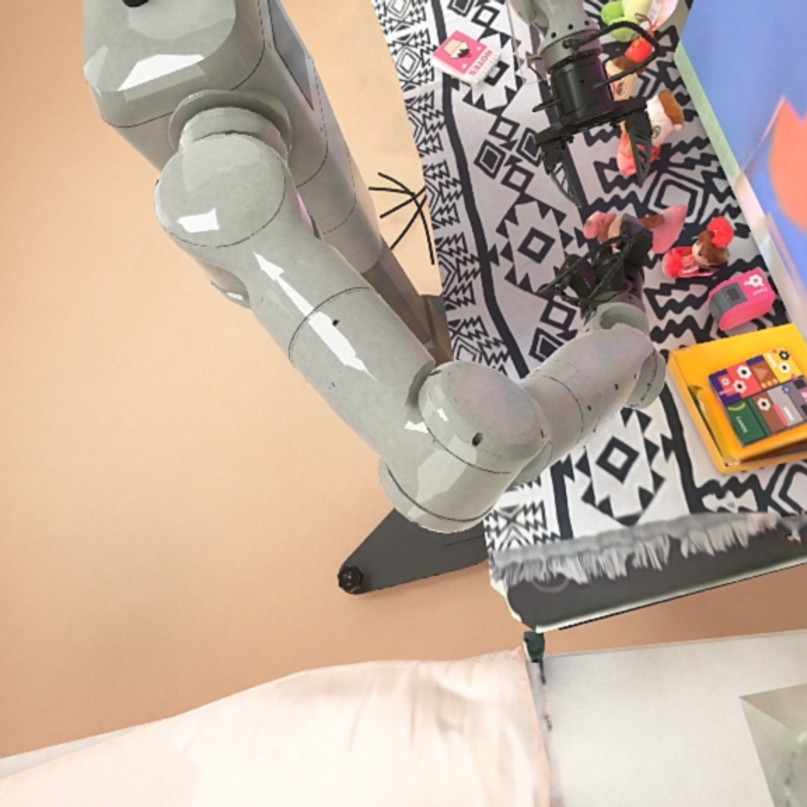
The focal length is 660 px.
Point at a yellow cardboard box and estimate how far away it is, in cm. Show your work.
Location: (712, 356)
Edge pixels: (748, 333), (777, 463)
Apparent size = √((777 - 748)² + (463 - 333)²) = 133 px
Actual size ≈ 18.7 cm
Depth = focal length × actual size / apparent size = 660 × 18.7 / 133 = 92.8 cm
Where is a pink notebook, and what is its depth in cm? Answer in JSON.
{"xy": [465, 60], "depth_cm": 127.0}
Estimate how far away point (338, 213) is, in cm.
79.3
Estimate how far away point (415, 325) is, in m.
1.162
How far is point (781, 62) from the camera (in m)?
0.894
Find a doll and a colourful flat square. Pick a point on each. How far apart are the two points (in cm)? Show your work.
Doll: pixel (712, 247), depth ≈ 97.0 cm
Colourful flat square: pixel (781, 401), depth ≈ 87.8 cm
Difference in the image plane ≈ 23.6 cm
Depth difference = 97.0 - 87.8 = 9.2 cm
Straight-line distance = √(difference in the image plane² + depth difference²) = √(23.6² + 9.2²) = 25.3 cm
